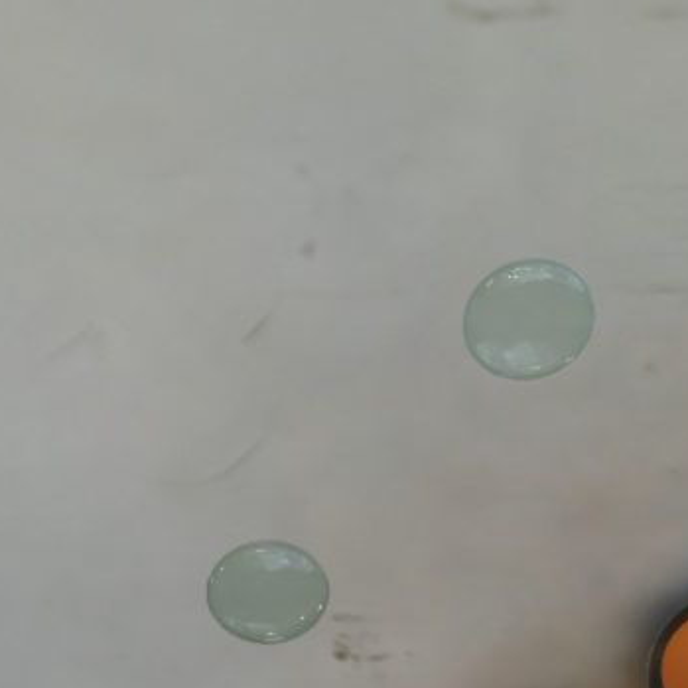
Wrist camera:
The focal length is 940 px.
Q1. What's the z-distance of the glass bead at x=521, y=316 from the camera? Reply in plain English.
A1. Approximately 133 mm.

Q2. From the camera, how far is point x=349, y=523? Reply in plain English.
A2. 157 mm or so.

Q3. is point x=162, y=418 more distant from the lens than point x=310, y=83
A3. Yes.

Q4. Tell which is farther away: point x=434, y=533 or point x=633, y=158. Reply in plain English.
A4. Point x=434, y=533 lies farther out.

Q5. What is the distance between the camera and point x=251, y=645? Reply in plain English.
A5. 168 mm or so.

